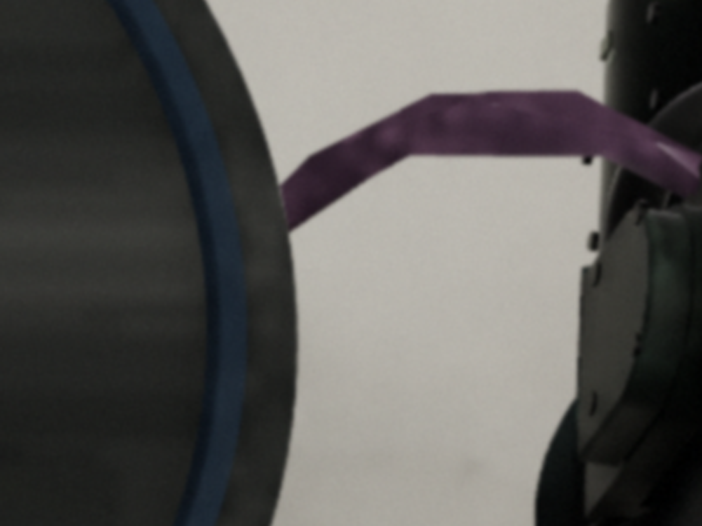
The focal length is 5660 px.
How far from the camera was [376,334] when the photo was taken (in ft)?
3.86

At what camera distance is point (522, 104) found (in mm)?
898

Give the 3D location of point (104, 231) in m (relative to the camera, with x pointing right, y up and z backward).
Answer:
(-0.038, 0.005, -0.868)

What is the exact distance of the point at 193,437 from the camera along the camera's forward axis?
2.808ft

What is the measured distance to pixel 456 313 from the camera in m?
1.18

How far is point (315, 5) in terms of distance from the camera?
1.21 meters

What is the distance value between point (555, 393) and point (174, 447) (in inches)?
13.15

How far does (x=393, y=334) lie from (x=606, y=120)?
0.30 m

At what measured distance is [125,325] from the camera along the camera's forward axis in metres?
0.86

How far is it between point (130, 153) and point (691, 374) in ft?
0.32

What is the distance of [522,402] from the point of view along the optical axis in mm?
1178

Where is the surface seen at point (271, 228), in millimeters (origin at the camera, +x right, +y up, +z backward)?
(-12, 5, -873)

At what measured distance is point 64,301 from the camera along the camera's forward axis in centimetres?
86.1

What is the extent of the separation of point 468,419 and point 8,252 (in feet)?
1.06

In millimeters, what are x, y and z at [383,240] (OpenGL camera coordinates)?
(7, 5, -1187)

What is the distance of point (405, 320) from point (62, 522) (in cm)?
34.1

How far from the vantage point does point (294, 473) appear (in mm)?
1158
